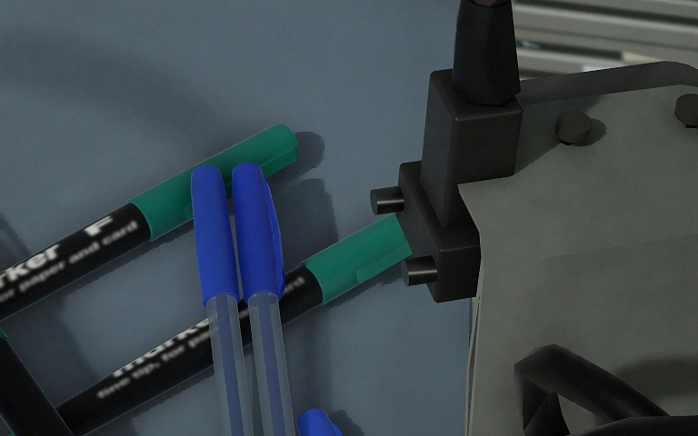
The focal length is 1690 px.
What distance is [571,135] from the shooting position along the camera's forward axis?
0.839ft

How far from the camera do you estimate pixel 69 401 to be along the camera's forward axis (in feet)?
1.330

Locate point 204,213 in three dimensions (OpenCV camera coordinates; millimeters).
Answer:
(-37, -1, 430)

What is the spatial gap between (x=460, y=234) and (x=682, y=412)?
43mm

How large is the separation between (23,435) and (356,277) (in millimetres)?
99

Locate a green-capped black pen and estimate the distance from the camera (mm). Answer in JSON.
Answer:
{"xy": [165, 367], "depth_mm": 413}

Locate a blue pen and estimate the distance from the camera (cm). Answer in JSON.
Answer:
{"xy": [239, 423], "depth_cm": 40.0}

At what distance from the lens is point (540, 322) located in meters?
0.243

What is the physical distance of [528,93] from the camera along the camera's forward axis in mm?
274

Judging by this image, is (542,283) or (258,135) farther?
(258,135)

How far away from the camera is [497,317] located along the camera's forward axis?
241 millimetres

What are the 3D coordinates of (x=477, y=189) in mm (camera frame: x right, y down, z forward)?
(19, -4, 250)

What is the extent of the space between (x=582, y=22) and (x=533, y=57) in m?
0.021

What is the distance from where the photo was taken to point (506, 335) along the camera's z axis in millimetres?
242

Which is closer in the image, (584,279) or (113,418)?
(584,279)

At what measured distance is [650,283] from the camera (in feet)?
0.806

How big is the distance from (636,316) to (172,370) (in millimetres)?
189

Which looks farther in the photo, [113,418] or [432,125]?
[113,418]

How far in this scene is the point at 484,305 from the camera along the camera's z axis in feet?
0.785
